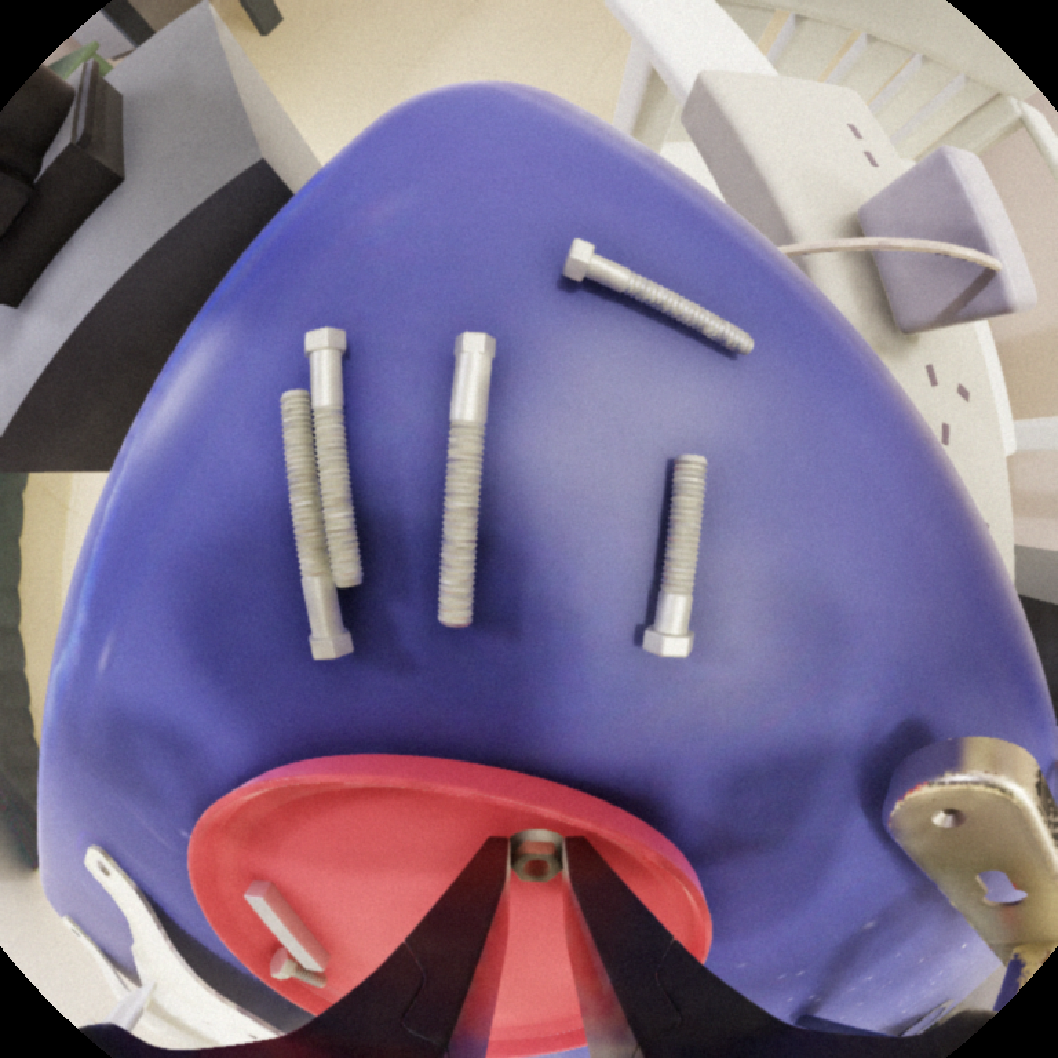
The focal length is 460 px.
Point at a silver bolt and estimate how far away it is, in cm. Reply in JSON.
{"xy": [460, 587], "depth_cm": 7.0}
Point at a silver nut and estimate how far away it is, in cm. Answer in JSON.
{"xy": [544, 856], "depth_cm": 7.2}
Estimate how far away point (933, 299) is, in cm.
8.9
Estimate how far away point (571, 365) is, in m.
0.072
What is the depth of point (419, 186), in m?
0.069
